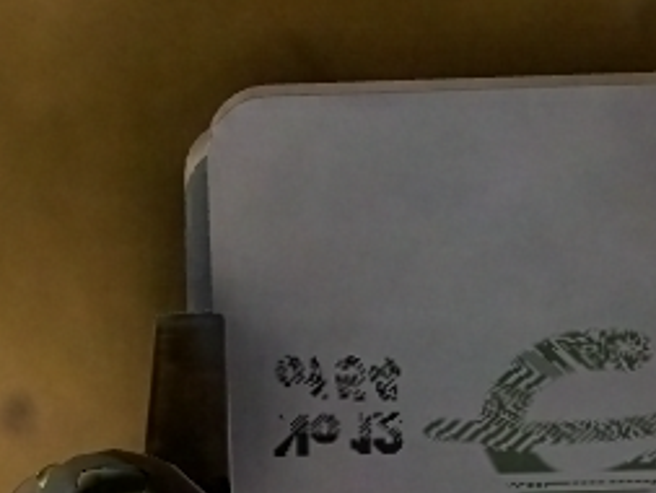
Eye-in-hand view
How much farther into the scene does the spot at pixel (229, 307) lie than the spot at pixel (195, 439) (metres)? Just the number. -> 0.025
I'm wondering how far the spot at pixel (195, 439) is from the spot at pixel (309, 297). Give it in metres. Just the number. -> 0.029
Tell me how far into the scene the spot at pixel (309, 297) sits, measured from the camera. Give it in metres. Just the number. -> 0.157
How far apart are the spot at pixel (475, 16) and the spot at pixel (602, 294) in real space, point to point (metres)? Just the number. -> 0.034
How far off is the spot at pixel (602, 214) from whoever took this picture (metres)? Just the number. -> 0.155
